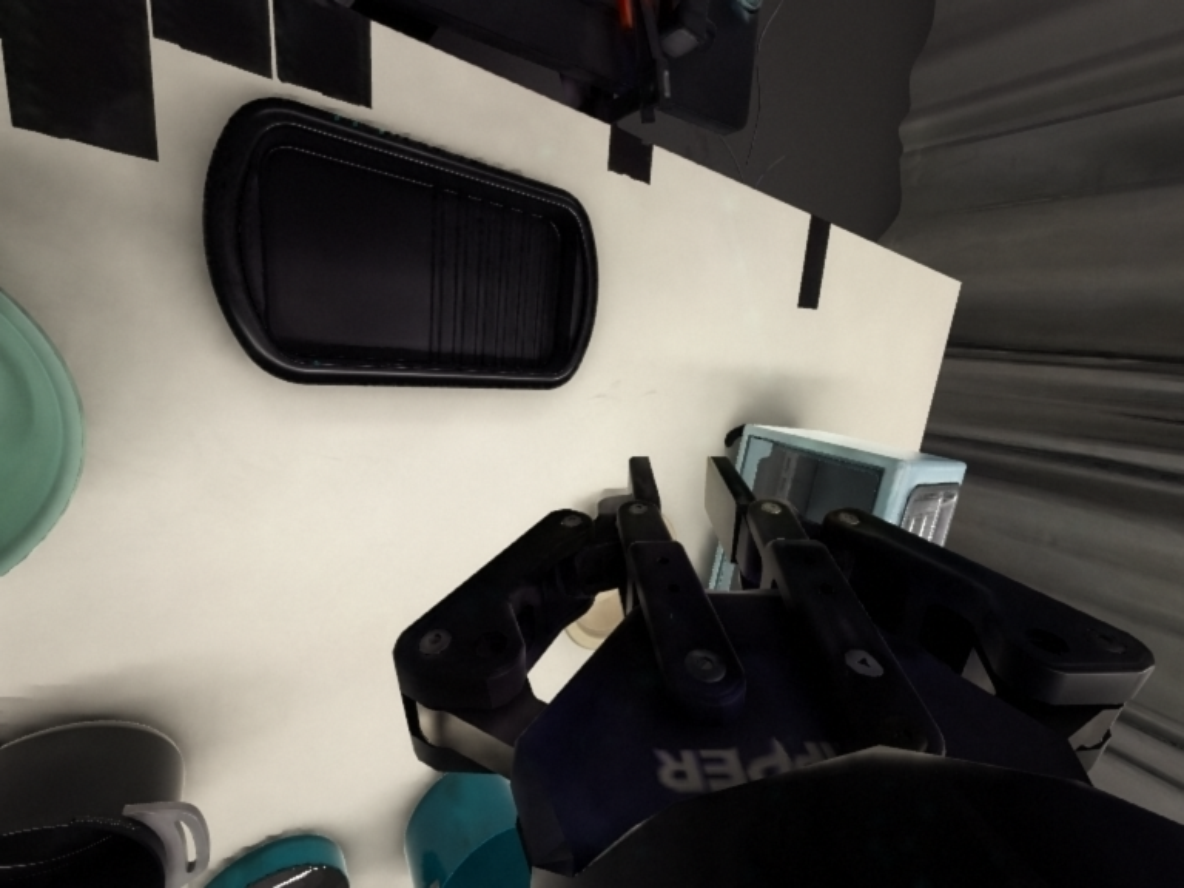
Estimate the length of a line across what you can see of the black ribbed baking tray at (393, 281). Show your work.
Physical size ~ 15.9 cm
Opposite edges: (356, 385), (433, 146)
Size in the image = sqrt((433 - 356)**2 + (385 - 146)**2) = 251 px
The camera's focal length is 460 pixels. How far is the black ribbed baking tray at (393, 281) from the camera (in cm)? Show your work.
Distance = focal length * physical size / size in the image = 460 * 15.9 / 251 = 29.1 cm
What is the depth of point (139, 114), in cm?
23.8
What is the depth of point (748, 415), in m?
0.603
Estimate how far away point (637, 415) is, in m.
0.488
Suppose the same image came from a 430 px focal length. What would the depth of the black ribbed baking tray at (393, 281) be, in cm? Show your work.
Distance = focal length * physical size / size in the image = 430 * 15.9 / 251 = 27.2 cm
